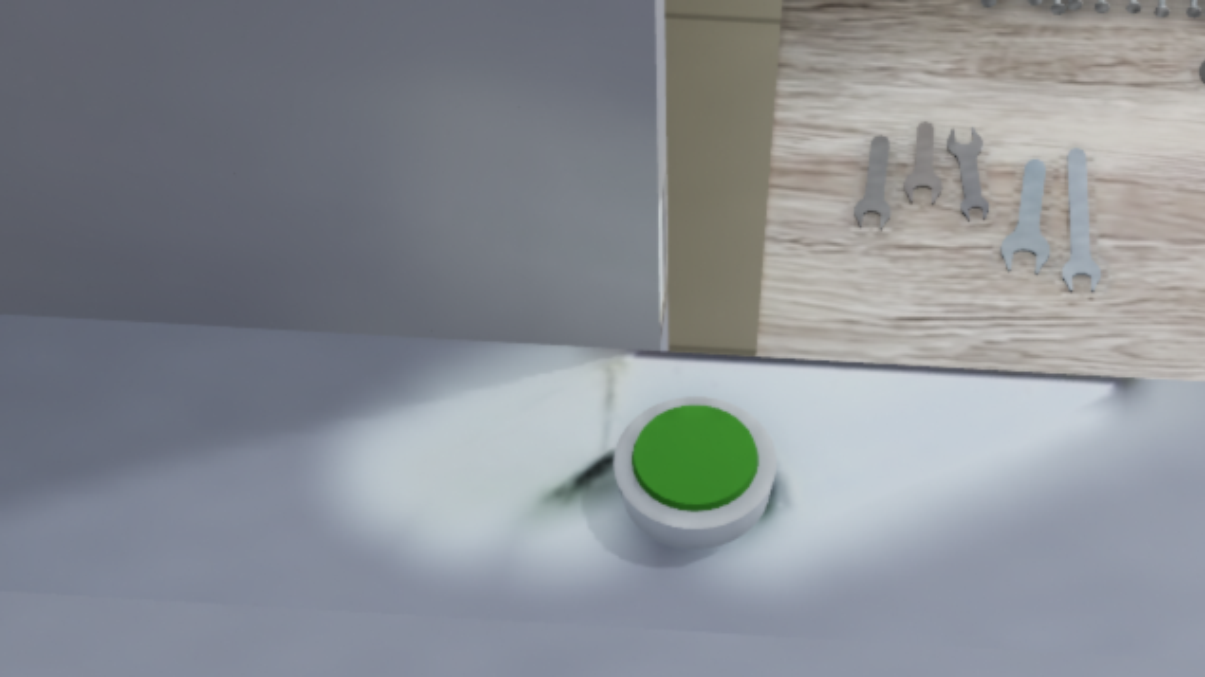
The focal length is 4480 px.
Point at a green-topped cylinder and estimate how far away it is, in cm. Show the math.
Position in the image: (723, 454)
Opposite edges: (614, 473), (776, 473)
Size in pixels = 776 − 614 = 162 px
Real size ≈ 7.1 cm
Distance = focal length × real size ÷ size in pixels = 4480 × 7.1 ÷ 162 = 196.3 cm
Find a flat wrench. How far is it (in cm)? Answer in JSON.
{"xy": [1031, 215], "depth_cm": 218.1}
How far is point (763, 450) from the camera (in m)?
1.977
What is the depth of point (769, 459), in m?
1.974
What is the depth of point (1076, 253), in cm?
216.8
